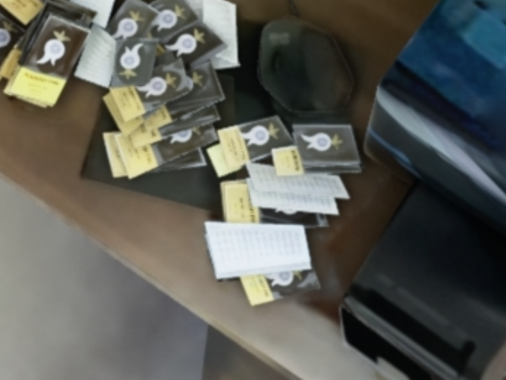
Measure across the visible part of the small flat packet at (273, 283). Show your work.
Actual span ~ 7.1 cm
Opposite edges: (245, 291), (315, 274)
Span in pixels = sqrt((315 - 245)**2 + (291 - 274)**2) = 72 px
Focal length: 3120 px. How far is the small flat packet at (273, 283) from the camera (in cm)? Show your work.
Depth = focal length * actual span / span in pixels = 3120 * 7.1 / 72 = 307.7 cm
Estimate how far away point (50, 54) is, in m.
3.079
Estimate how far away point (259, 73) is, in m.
3.108
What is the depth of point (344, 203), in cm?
307.9
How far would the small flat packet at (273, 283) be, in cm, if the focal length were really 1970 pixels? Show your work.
Depth = focal length * actual span / span in pixels = 1970 * 7.1 / 72 = 194.3 cm
